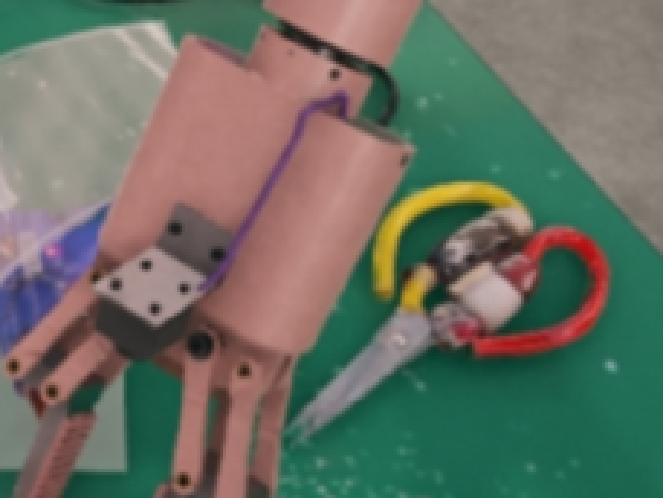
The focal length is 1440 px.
Query: The scissors near (x=406, y=340) is how far from the camera? Answer in m. Leave out the unit.
Result: 0.659
Query: Tell me how far into the scene the surface at (x=186, y=88) sits, measured from the camera. Answer in m. Leave out the unit.
Result: 0.485
Query: Could you estimate how far the surface at (x=15, y=36) is from the camera? Answer in m. Leave out the unit.
Result: 0.786
